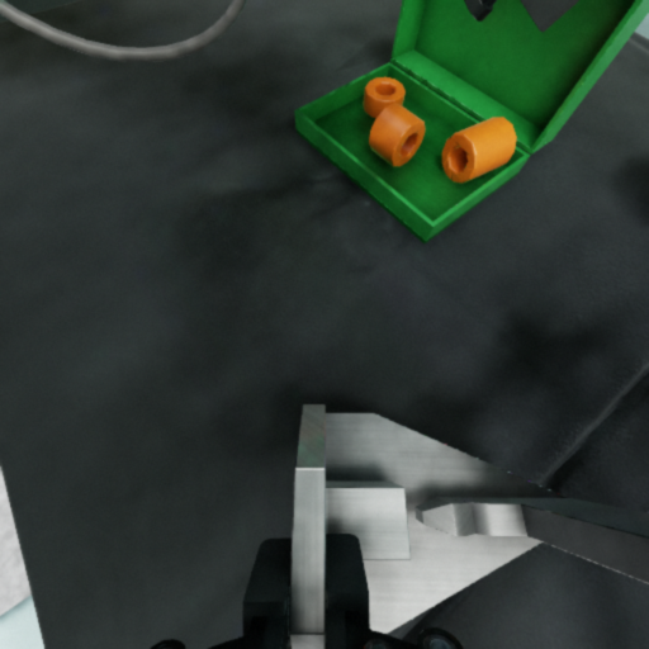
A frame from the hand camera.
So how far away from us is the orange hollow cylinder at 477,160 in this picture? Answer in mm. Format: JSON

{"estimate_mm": 186}

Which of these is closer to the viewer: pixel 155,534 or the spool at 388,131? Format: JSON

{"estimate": "pixel 155,534"}

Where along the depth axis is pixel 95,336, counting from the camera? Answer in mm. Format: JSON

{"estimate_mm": 169}

